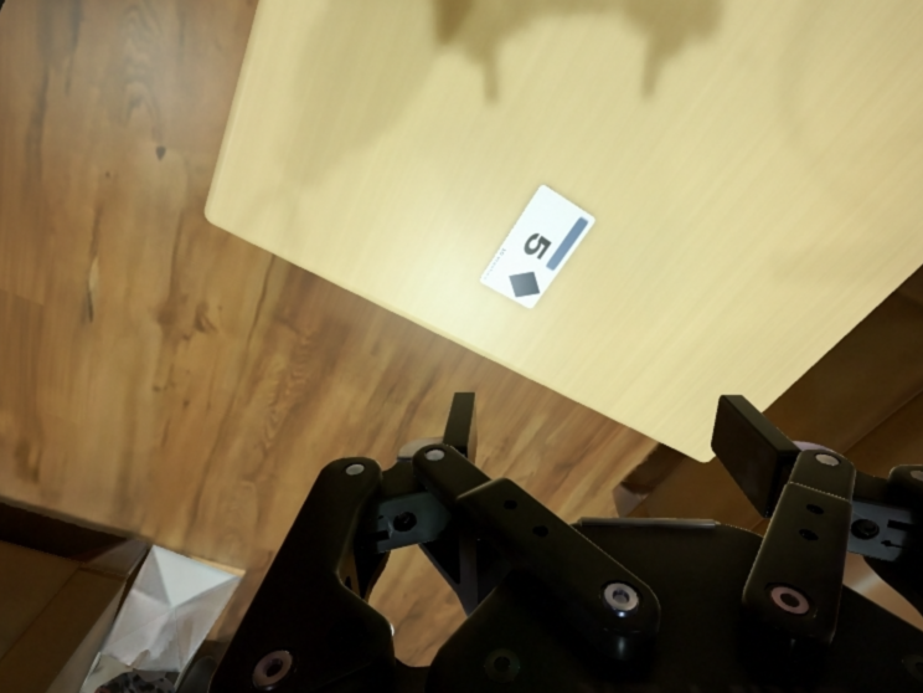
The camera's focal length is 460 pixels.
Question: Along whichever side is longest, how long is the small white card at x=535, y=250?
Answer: ~85 mm.

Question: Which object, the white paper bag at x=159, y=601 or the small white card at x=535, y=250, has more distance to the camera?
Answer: The white paper bag.

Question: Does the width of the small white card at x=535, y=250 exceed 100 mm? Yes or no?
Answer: No.

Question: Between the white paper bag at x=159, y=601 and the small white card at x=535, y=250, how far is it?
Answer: ~1324 mm.

